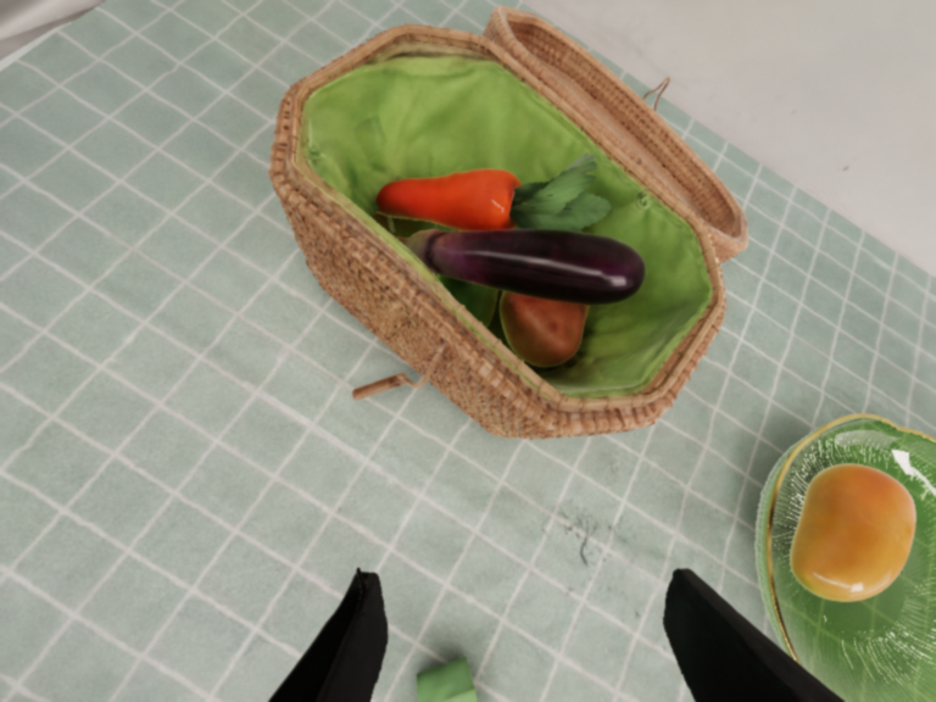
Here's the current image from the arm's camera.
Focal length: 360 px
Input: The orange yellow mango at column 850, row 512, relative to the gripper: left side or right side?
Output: Right.
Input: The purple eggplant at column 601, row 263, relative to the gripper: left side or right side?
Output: Right.
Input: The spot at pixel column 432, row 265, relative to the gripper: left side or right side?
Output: Left.
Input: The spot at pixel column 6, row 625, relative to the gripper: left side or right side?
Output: Left.
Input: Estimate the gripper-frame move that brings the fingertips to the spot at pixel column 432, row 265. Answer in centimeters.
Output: Left 3.9 centimeters / up 8.3 centimeters / forward 16.4 centimeters.
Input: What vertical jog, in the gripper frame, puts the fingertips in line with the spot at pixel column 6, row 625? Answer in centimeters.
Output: Down 11.7 centimeters.
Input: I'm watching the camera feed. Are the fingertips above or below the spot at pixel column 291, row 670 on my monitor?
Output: Above.
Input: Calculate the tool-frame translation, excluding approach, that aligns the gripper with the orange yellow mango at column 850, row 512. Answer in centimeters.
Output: Right 26.6 centimeters / down 9.4 centimeters.
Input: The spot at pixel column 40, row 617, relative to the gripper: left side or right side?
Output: Left.
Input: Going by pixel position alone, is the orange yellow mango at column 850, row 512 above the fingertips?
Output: Yes.
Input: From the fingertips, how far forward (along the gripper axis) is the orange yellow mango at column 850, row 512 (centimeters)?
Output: 14.6 centimeters.
